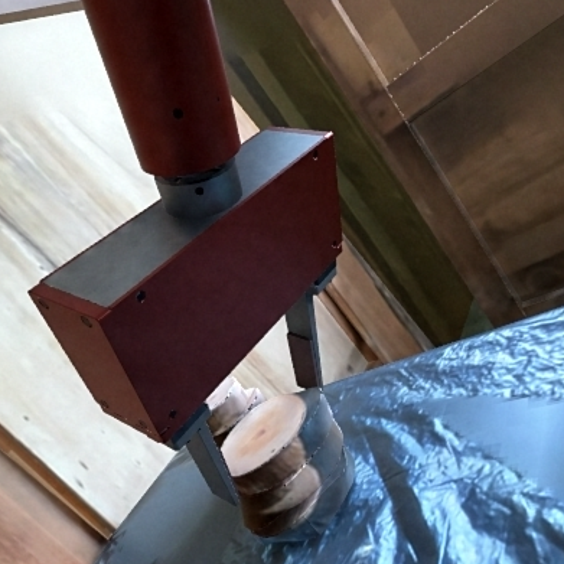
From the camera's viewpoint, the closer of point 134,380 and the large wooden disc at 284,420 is point 134,380.
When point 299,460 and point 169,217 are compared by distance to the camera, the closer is point 169,217.
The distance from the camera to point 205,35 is 0.19m.
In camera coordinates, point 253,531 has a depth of 0.31m.
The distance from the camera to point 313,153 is 0.27m.
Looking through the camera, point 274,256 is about 0.25m away.
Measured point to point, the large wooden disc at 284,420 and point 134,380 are 0.16m apart.
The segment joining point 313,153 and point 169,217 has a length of 0.09m.
